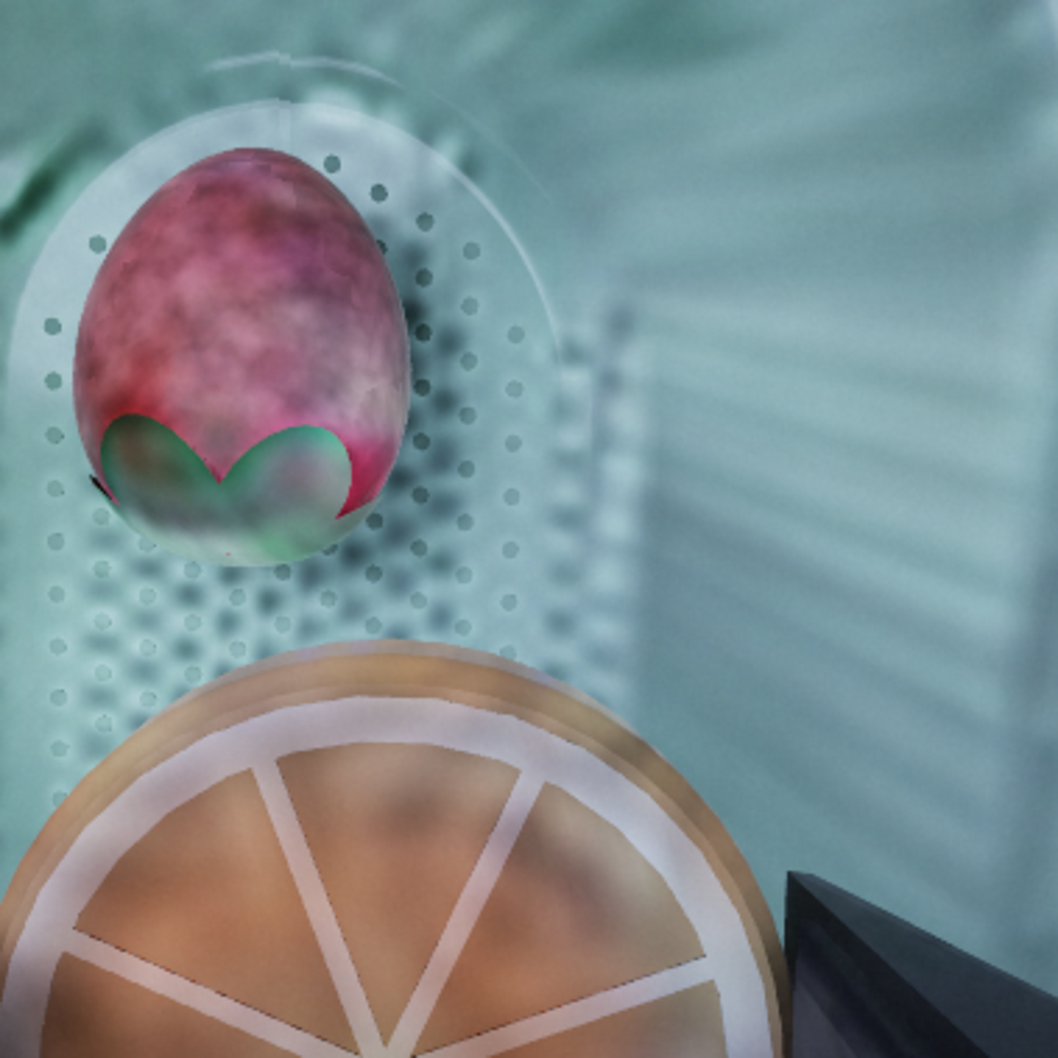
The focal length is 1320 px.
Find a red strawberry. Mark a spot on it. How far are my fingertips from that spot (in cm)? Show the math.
Where the fingertips would meet: pixel (390, 986), depth ≈ 10.4 cm
Red strawberry: pixel (249, 436), depth ≈ 17.2 cm
Forward = object depth - fingertip depth = 17.2 - 10.4 = 6.8 cm
Right of the fingertips ≈ -2.0 cm
Down from the fingertips ≈ -5.4 cm
Straight-line distance = sqrt(forward^2 + right^2 + down^2) = sqrt(6.8^2 + (-2.0)^2 + (-5.4)^2) = 8.9 cm
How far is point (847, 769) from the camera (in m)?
0.159
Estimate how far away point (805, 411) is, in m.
0.167
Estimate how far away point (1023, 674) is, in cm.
13.2
